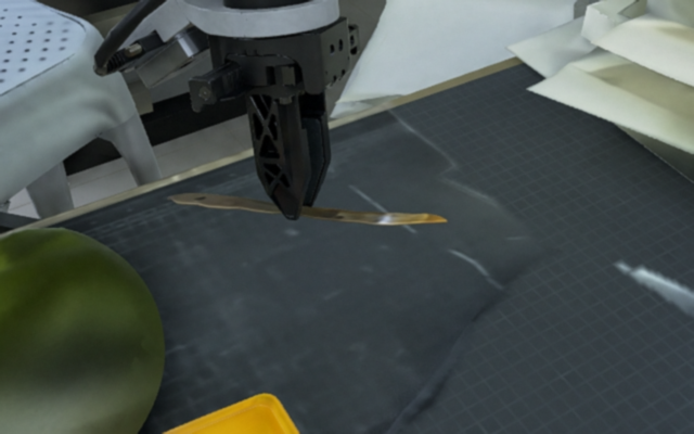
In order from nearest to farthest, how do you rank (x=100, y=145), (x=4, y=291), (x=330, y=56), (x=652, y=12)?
(x=330, y=56) < (x=4, y=291) < (x=652, y=12) < (x=100, y=145)

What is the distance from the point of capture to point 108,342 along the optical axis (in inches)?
17.36

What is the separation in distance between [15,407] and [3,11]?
0.78m

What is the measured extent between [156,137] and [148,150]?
2.442 ft

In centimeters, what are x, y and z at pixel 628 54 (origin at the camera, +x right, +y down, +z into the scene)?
(18.6, -10.7, 53.5)

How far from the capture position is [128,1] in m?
1.62

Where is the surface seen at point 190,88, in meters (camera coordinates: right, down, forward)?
(-0.072, -0.059, 0.370)

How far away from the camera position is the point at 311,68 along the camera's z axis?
38.1 centimetres

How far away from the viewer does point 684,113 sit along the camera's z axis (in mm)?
572

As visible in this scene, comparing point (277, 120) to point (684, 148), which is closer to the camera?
point (277, 120)

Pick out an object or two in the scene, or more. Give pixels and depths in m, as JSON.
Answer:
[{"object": "thin utensil", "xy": [385, 219], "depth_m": 0.419}]

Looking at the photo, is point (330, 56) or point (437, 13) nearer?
point (330, 56)

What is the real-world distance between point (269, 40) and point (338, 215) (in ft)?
0.34

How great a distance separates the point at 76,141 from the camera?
101.6 cm

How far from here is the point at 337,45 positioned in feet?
1.29

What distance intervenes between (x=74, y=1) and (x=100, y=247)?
3.935 feet

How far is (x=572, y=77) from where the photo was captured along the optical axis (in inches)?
23.96

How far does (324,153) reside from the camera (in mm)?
431
